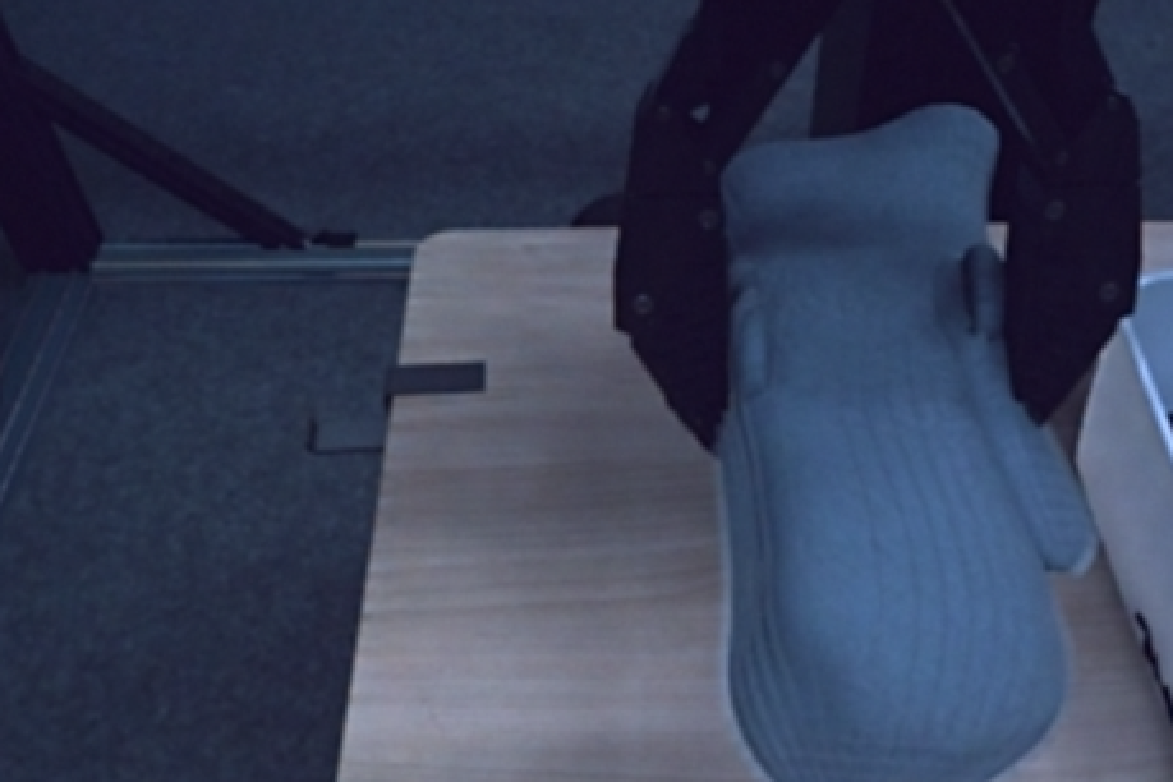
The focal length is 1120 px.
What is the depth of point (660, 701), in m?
0.418
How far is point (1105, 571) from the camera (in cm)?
46.9
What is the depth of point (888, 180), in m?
0.351
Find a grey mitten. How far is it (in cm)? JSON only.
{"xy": [944, 640], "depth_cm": 25.1}
